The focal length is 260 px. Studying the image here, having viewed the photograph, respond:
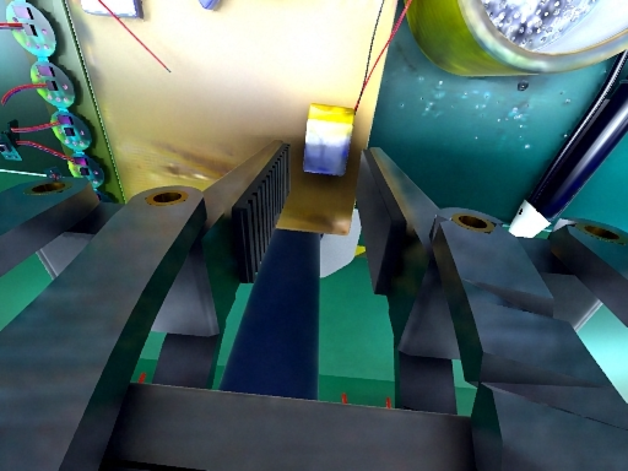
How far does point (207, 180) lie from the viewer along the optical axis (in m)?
0.131

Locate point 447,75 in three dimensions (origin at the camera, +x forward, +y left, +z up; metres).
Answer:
(0.139, -0.072, 0.087)

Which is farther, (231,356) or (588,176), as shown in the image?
(231,356)

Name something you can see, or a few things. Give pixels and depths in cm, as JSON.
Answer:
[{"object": "battery", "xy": [323, 146], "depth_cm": 11.5}, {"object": "black soldering iron", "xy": [583, 163], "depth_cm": 14.7}]

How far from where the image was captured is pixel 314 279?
65.5 centimetres

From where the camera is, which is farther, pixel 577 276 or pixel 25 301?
pixel 25 301

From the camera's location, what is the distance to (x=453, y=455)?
1.8cm

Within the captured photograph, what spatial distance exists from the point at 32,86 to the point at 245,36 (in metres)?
0.090

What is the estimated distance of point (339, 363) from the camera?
4.997 feet

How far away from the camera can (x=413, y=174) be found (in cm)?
16.8

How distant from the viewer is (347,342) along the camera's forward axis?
4.661ft

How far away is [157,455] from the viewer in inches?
0.69

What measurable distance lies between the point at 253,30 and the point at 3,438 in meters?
0.124

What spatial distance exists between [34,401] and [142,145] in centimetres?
13.6

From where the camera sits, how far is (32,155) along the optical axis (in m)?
0.168

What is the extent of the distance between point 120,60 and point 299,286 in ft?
1.706

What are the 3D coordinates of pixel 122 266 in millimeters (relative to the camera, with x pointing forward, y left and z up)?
(26, 20, -3)

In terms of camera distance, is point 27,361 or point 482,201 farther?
point 482,201
